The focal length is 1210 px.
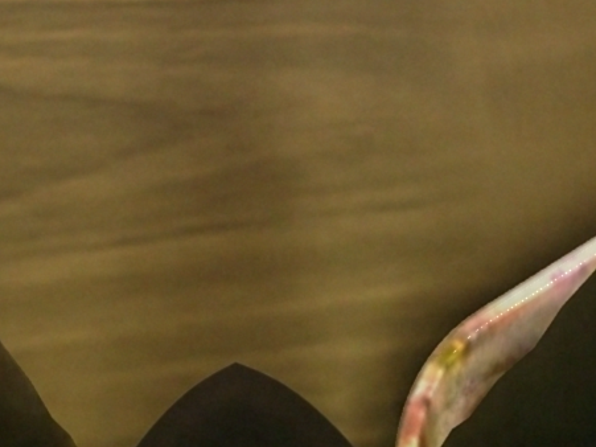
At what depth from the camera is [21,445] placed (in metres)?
0.067

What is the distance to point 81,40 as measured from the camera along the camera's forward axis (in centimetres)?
18.8

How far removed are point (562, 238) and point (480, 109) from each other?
0.023m

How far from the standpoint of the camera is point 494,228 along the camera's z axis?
0.180m

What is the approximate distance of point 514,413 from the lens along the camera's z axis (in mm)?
67

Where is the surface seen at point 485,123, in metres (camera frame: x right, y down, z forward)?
(0.029, -0.015, 0.186)

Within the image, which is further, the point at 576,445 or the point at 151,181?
the point at 151,181

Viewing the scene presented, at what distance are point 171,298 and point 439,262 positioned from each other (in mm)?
39

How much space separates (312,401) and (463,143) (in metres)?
0.046

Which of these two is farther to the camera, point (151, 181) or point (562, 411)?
point (151, 181)

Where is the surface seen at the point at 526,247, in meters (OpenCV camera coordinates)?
(0.033, 0.004, 0.179)

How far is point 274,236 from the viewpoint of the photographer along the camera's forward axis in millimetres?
178

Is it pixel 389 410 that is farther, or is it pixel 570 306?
pixel 389 410

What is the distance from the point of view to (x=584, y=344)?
0.183ft

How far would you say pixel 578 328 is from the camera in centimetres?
5.7

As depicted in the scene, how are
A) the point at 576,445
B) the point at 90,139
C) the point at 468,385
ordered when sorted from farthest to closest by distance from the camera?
1. the point at 90,139
2. the point at 468,385
3. the point at 576,445

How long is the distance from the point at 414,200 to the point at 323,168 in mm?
14

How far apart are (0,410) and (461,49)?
140mm

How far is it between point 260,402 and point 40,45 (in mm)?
113

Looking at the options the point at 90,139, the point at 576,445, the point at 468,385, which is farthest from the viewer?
the point at 90,139

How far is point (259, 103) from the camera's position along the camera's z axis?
18.5cm

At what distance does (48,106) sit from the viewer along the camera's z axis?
7.23 inches

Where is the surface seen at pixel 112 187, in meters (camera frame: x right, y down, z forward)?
(-0.028, -0.005, 0.179)
